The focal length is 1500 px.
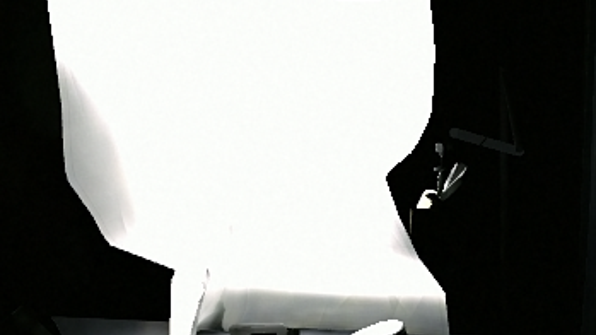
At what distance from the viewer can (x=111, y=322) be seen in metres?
3.143

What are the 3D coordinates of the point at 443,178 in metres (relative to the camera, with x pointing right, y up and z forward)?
(0.255, -0.020, 2.634)

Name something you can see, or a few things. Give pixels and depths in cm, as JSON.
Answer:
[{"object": "white curtain", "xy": [192, 318], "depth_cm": 288.1}]

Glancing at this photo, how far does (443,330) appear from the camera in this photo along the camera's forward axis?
118.38 inches

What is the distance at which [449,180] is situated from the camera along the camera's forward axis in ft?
8.631

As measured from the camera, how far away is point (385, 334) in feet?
8.051

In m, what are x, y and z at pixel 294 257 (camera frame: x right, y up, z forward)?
(-0.007, -0.177, 2.965)

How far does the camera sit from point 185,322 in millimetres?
2908

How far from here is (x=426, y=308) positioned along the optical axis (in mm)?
2984

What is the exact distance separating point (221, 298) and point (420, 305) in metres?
0.405

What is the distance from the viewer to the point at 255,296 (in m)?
3.045

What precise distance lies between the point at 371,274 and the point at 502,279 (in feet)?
1.693

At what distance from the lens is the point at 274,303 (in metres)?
3.049
